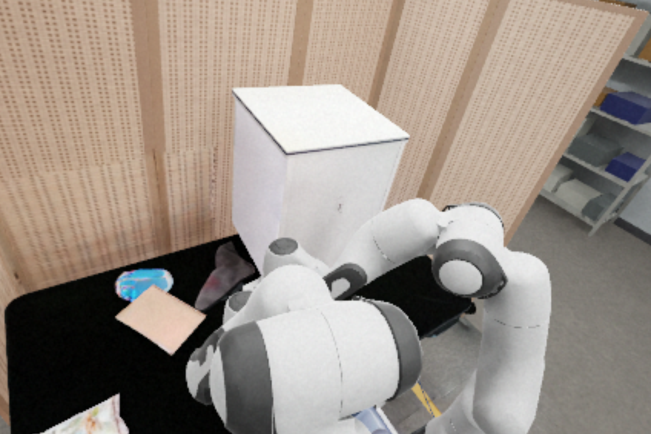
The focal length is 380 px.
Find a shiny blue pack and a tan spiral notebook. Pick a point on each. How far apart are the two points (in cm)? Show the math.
Shiny blue pack: at (131, 290), depth ≈ 117.8 cm
Tan spiral notebook: at (148, 310), depth ≈ 113.5 cm
Difference across the image ≈ 8.9 cm
Depth difference = 117.8 − 113.5 = 4.3 cm
Straight-line distance = √(difference across the image² + depth difference²) = √(8.9² + 4.3²) = 9.9 cm
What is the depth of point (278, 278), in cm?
45.2
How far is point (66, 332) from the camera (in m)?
1.063
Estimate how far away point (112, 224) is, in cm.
141.1
